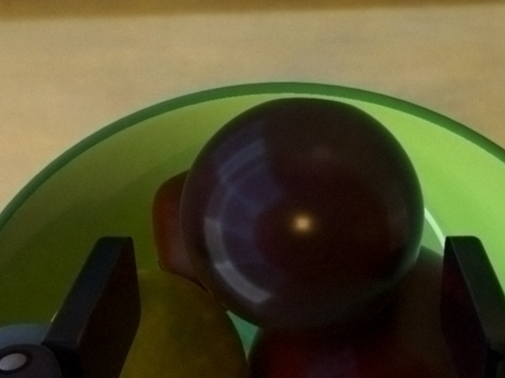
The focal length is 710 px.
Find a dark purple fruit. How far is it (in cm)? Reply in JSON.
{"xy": [343, 215], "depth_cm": 13.9}
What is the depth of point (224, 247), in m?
0.142
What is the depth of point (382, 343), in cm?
16.2
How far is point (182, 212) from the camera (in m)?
0.152
